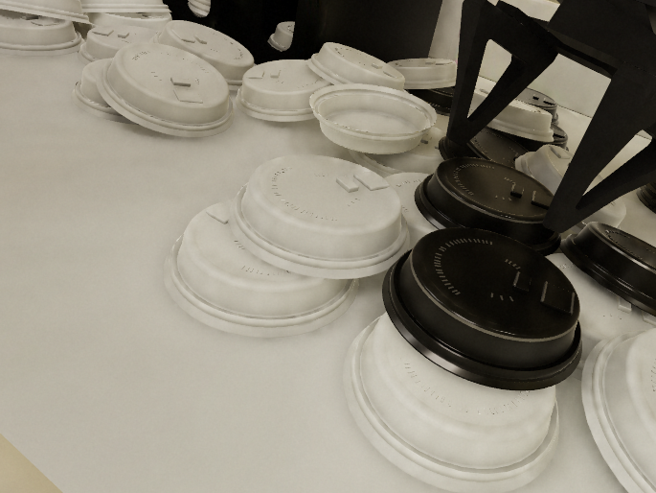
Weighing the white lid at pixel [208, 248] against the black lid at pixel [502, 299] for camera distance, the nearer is the black lid.
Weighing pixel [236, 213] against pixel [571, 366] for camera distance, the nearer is pixel [571, 366].
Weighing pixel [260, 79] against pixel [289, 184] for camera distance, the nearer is pixel [289, 184].
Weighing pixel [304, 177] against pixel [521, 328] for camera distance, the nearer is pixel [521, 328].
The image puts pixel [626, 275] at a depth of 223 mm.
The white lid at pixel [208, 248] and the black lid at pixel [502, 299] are 118 mm apart.
